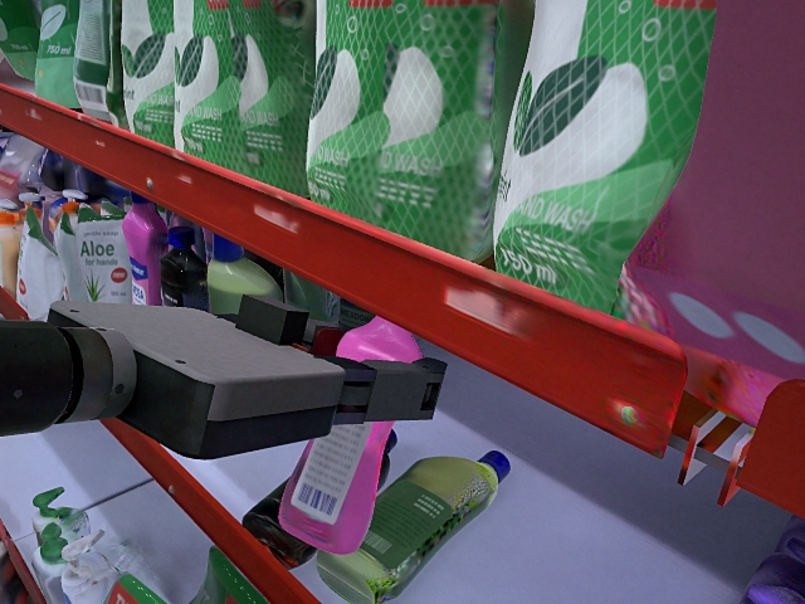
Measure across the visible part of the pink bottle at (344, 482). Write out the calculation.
Real span: about 7.2 cm
Edges: (293, 471), (375, 490)
Span in pixels = sqrt((375 - 293)^2 + (490 - 471)^2) = 84 px
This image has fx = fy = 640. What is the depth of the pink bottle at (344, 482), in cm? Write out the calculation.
Depth = focal length * real span / span in pixels = 640 * 7.2 / 84 = 54.9 cm
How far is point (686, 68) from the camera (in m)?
0.23
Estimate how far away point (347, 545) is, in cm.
51.0
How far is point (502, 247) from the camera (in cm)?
29.7
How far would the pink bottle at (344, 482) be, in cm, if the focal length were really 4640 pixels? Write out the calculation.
Depth = focal length * real span / span in pixels = 4640 * 7.2 / 84 = 397.7 cm
